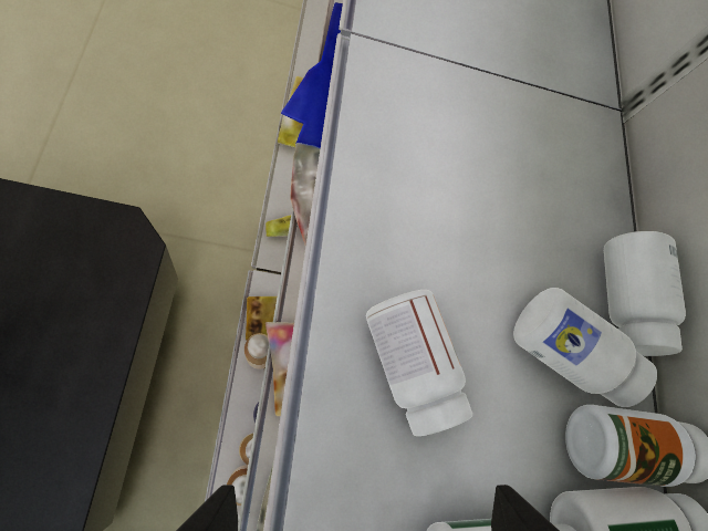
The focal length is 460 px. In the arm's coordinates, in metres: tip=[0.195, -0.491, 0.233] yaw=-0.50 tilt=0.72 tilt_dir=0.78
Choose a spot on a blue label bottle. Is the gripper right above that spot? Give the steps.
Blue label bottle: pixel (591, 346)
Where the gripper would land: (284, 456)
Offset right in the image: about 0.192 m
Offset up in the image: about 0.067 m
Image right, in the arm's axes = (cos(yaw), sin(yaw)) = (cos(-0.50), sin(-0.50)) = (0.878, -0.479)
Image up, in the arm's axes = (-sin(yaw), cos(yaw)) = (0.479, 0.878)
Move = offset right * image right + offset up * image up = 0.192 * (0.878, -0.479) + 0.067 * (0.479, 0.878) = (0.201, -0.033) m
Target = tip + move = (0.195, -0.491) + (0.201, -0.033) = (0.396, -0.524) m
Distance to move = sqrt(0.201^2 + (-0.033)^2) = 0.204 m
Lined up (within 0.02 m)? 0.204 >= 0.02, so no
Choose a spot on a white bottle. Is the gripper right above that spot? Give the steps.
White bottle: pixel (408, 350)
Where the gripper would land: (284, 456)
Offset right in the image: about 0.066 m
Offset up in the image: about 0.061 m
Image right, in the arm's axes = (cos(yaw), sin(yaw)) = (cos(-0.50), sin(-0.50)) = (0.878, -0.479)
Image up, in the arm's axes = (-sin(yaw), cos(yaw)) = (0.479, 0.878)
Move = offset right * image right + offset up * image up = 0.066 * (0.878, -0.479) + 0.061 * (0.479, 0.878) = (0.087, 0.022) m
Target = tip + move = (0.195, -0.491) + (0.087, 0.022) = (0.282, -0.469) m
Distance to move = sqrt(0.087^2 + 0.022^2) = 0.090 m
Lined up (within 0.02 m)? 0.090 >= 0.02, so no
